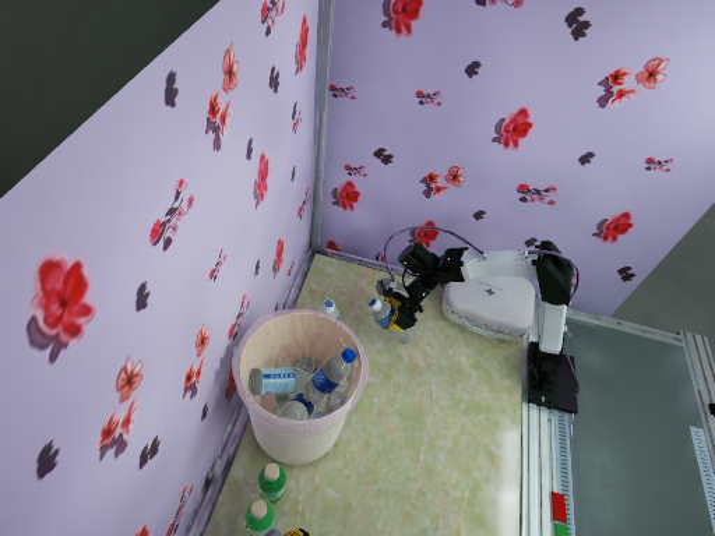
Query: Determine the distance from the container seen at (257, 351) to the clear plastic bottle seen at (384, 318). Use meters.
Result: 0.36 m
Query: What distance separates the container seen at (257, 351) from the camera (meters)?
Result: 1.09 m
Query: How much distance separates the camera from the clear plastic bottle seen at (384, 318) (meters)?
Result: 1.29 m
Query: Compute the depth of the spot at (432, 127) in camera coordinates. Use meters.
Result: 1.26 m
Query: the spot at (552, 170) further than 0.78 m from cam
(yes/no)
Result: yes
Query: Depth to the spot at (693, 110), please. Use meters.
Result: 1.09 m
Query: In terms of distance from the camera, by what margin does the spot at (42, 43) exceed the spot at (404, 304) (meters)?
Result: 0.47 m
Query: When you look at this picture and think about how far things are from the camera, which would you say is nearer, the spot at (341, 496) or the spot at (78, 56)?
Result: the spot at (341, 496)
